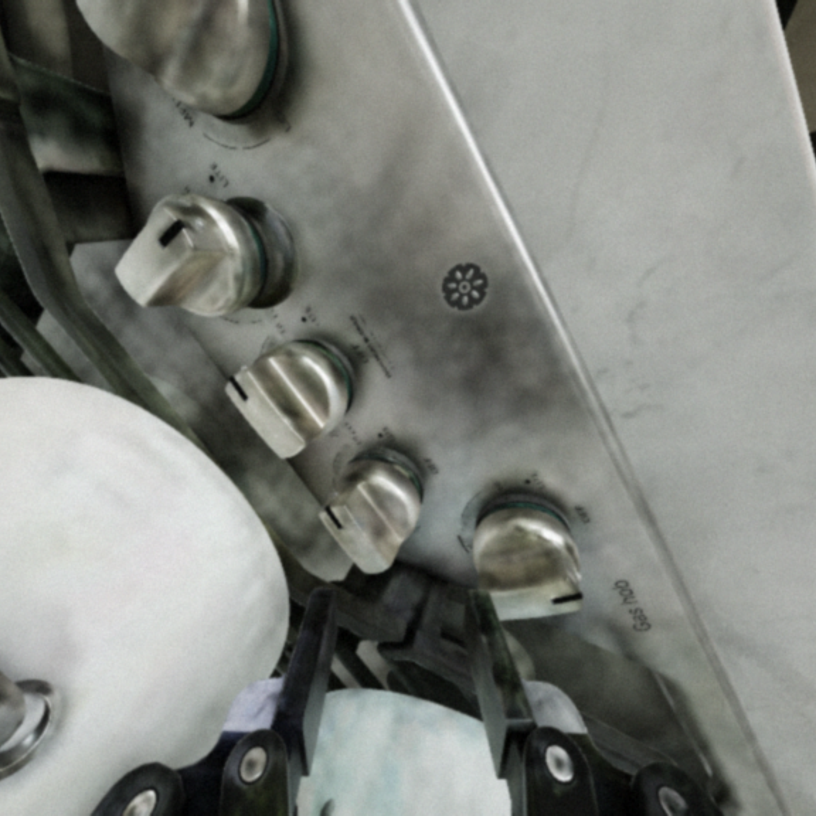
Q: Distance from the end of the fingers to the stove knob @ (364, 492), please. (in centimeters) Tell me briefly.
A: Distance is 4.3 cm.
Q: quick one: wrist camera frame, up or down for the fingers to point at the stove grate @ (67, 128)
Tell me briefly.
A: Up, in its own frame.
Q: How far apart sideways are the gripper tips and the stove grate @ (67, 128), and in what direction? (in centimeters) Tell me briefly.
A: Roughly 12.8 cm to the left for the stove grate @ (67, 128).
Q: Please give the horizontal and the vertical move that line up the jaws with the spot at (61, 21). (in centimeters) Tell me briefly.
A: Correction is 15.7 cm to the left and 21.7 cm up.
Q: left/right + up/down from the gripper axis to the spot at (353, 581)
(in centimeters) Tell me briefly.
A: Go 2.4 cm to the left and 5.7 cm down.
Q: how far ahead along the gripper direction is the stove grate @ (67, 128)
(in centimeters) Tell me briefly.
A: Approximately 7.4 cm.
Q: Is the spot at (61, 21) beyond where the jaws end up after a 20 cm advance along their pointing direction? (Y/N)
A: N
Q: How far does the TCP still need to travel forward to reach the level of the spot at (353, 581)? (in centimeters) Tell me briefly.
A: 6.1 cm.
